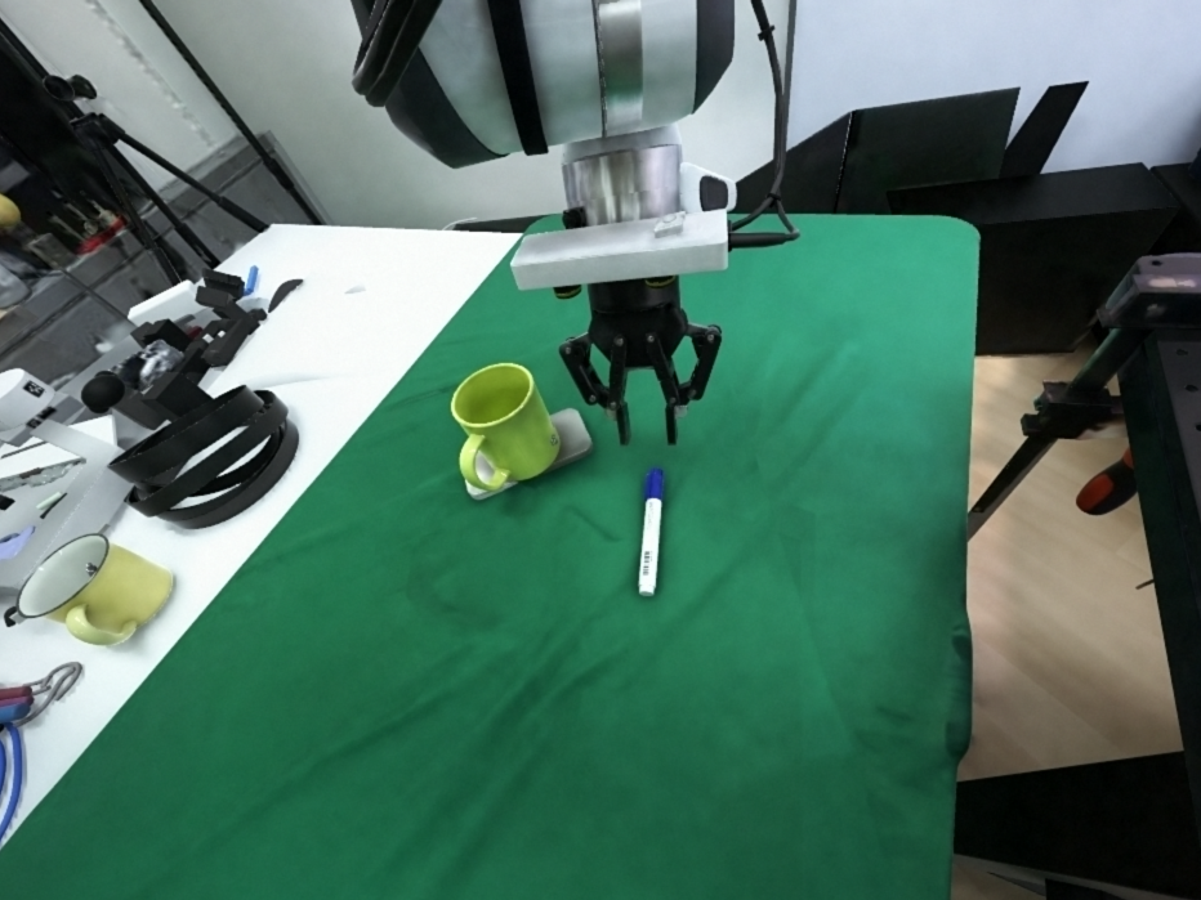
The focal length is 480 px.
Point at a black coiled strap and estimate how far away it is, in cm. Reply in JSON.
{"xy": [224, 513], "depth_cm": 62.5}
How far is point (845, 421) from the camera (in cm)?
48.7
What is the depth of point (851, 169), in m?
1.267
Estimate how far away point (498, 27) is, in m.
0.203
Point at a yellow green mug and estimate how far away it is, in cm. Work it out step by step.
Location: (523, 420)
Opposite edges: (481, 369), (519, 480)
Size in pixels = sqrt((519 - 481)^2 + (480 - 369)^2) = 117 px
Actual size: about 12.3 cm
Distance = focal length * actual size / size in pixels = 480 * 12.3 / 117 = 50.5 cm
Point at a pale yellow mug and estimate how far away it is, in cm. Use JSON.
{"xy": [72, 603], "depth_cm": 49.5}
